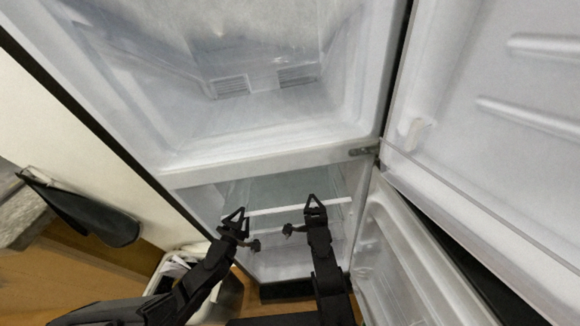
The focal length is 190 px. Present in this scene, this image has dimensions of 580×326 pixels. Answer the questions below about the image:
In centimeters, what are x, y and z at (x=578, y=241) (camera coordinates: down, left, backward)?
(6.7, -24.5, -15.7)

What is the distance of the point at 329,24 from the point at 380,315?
0.880 metres

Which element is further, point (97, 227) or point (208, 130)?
point (97, 227)

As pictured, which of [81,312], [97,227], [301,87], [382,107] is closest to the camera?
[81,312]

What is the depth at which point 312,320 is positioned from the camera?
77.0 centimetres

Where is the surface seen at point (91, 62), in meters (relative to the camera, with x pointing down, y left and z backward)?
(-0.160, 0.316, -0.294)

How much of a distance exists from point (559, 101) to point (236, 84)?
645 mm

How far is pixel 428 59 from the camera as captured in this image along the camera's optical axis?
0.606ft

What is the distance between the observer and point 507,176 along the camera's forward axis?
186 mm

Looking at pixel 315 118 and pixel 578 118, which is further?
pixel 315 118

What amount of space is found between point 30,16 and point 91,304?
0.357m

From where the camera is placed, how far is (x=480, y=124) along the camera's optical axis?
0.189 metres

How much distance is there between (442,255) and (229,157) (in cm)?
39.9

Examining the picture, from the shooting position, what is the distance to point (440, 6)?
0.156m

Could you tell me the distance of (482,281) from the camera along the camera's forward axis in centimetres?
21.4

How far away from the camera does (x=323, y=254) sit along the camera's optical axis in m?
0.466

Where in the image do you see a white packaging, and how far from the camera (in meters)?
(177, 273), 0.784 meters

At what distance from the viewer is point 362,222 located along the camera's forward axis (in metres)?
0.436
